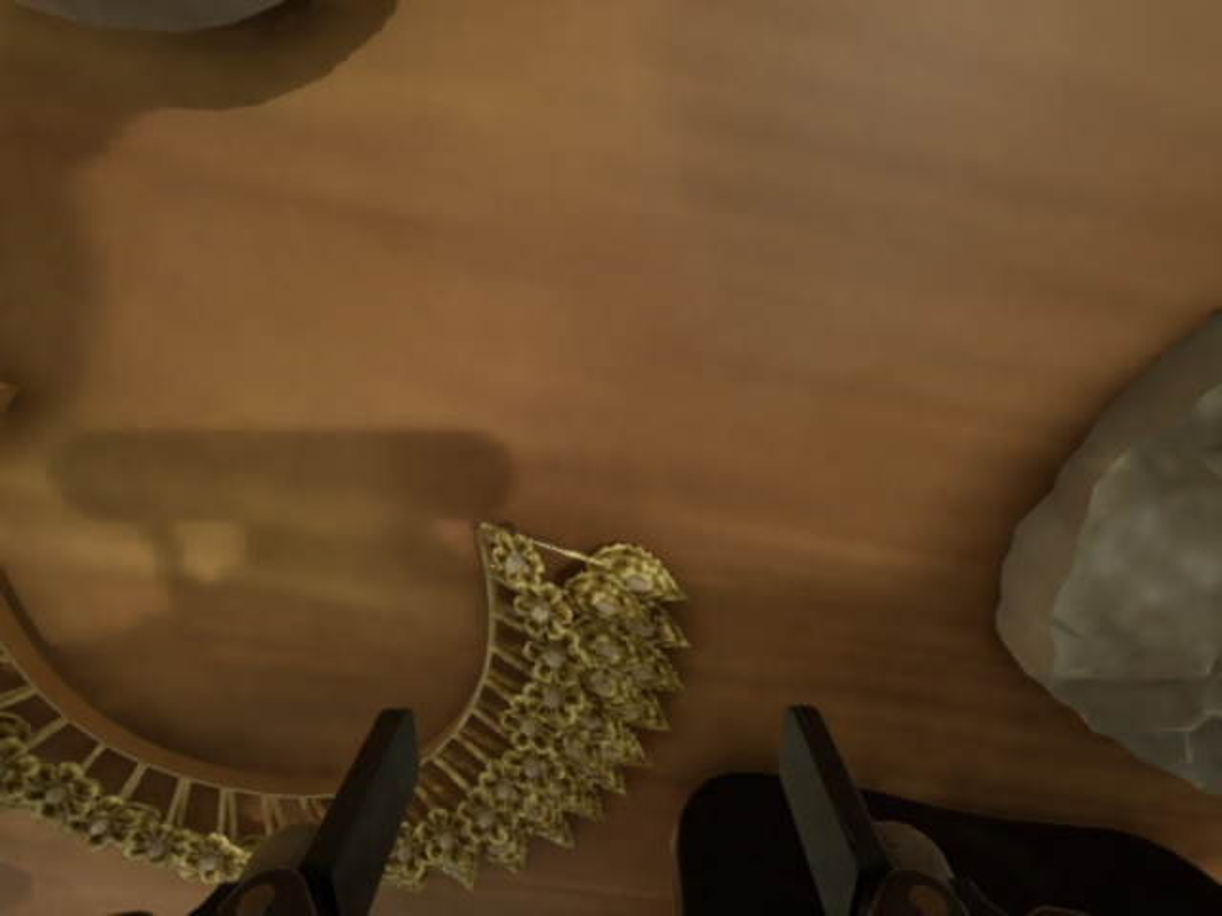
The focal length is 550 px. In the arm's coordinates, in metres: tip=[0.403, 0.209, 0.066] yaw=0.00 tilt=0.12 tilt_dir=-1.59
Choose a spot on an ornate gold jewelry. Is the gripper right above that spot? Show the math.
Ornate gold jewelry: pixel (566, 750)
Where the gripper would land: (602, 596)
Gap right in the image ≈ -0.015 m
Gap up in the image ≈ -0.076 m
Image right, in the arm's axes = (cos(yaw), sin(yaw)) = (cos(0.00), sin(0.00)) = (1.000, 0.000)
Image up, in the arm's axes = (-sin(yaw), cos(yaw)) = (0.000, 1.000)
Move = gap right × image right + gap up × image up = -0.015 × (1.000, 0.000) + (-0.076) × (0.000, 1.000) = (-0.015, -0.076) m
Goal = tip + move = (0.403, 0.209) + (-0.015, -0.076) = (0.388, 0.133) m
Distance to move = √((-0.015)² + (-0.076)²) = 0.077 m
Lined up (within 0.02 m)? 0.077 ≥ 0.02, so no
